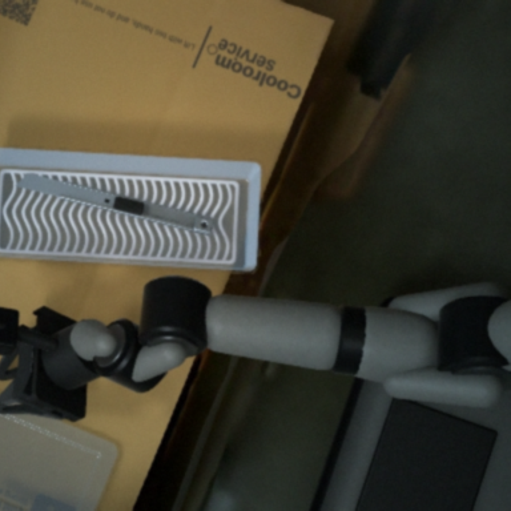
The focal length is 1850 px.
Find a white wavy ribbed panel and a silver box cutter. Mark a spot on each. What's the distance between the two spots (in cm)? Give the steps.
White wavy ribbed panel: pixel (236, 209), depth ≈ 190.5 cm
Silver box cutter: pixel (192, 222), depth ≈ 190.2 cm
Gap across the image ≈ 4.7 cm
Depth gap = 190.5 - 190.2 = 0.3 cm
Distance = sqrt(gap across the image^2 + depth gap^2) = sqrt(4.7^2 + 0.3^2) = 4.7 cm
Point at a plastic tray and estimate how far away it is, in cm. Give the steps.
Location: (214, 168)
Edges: (116, 267), (122, 151)
Size in pixels = sqrt((122 - 116)^2 + (267 - 151)^2) = 116 px
Real size ≈ 11.6 cm
Distance = focal length * real size / size in pixels = 1850 * 11.6 / 116 = 185.0 cm
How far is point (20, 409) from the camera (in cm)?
183.6
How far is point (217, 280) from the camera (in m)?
1.907
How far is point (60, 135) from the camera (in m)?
1.920
